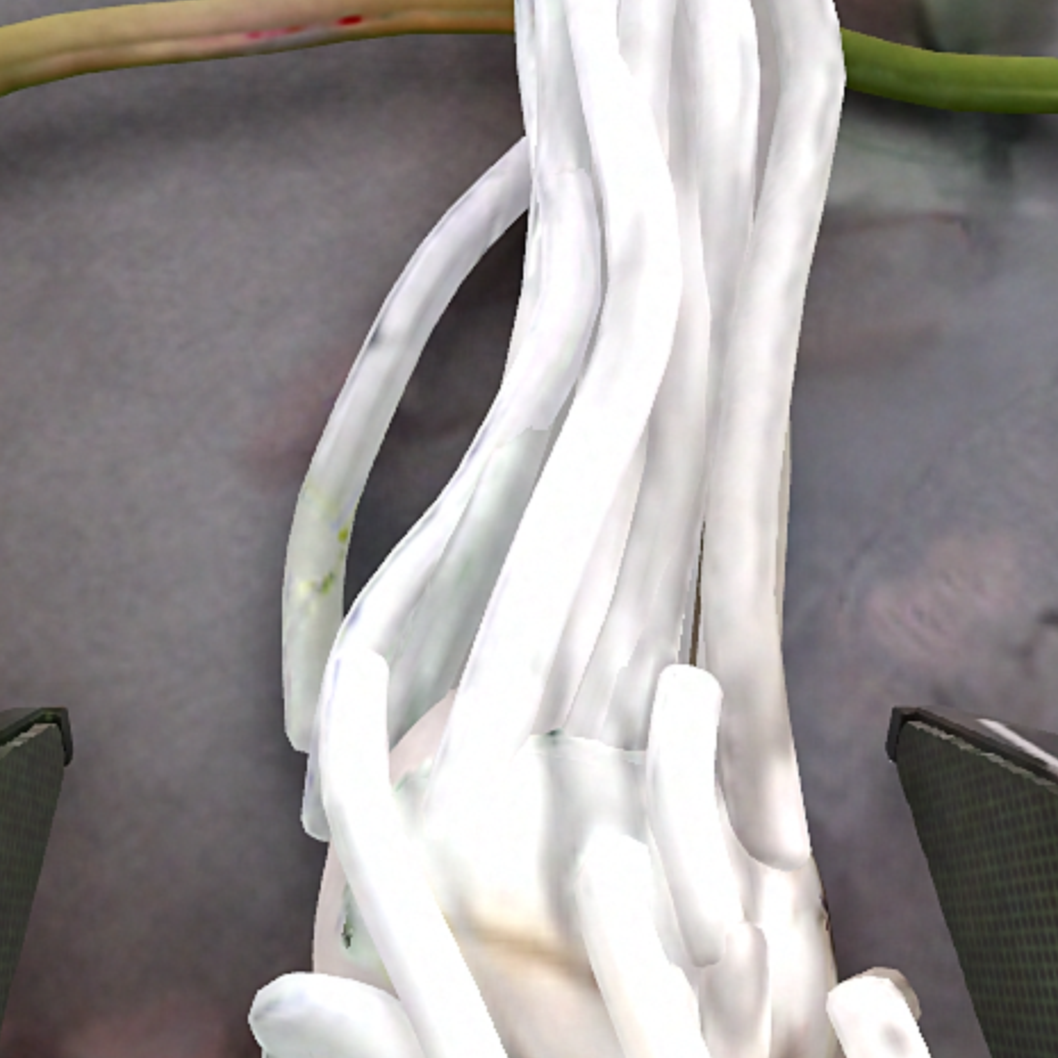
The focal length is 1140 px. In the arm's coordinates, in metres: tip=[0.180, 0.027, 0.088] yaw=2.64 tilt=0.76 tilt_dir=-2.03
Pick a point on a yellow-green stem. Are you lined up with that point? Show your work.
Yellow-green stem: at (387, 12)
Going straight down, the gripper lands at: (491, 754)
Error right in the image ≈ -0.013 m
Error up in the image ≈ 0.088 m
Image right, in the arm's axes = (cos(yaw), sin(yaw)) = (cos(2.64), sin(2.64)) = (-0.877, 0.481)
Image up, in the arm's axes = (-sin(yaw), cos(yaw)) = (-0.481, -0.877)
Move = error right × image right + error up × image up = -0.013 × (-0.877, 0.481) + 0.088 × (-0.481, -0.877) = (-0.031, -0.083) m
Target = tip + move = (0.180, 0.027) + (-0.031, -0.083) = (0.149, -0.056) m
Length of the move = √((-0.031)² + (-0.083)²) = 0.089 m
Lined up (within 0.02 m)? 0.089 ≥ 0.02, so no
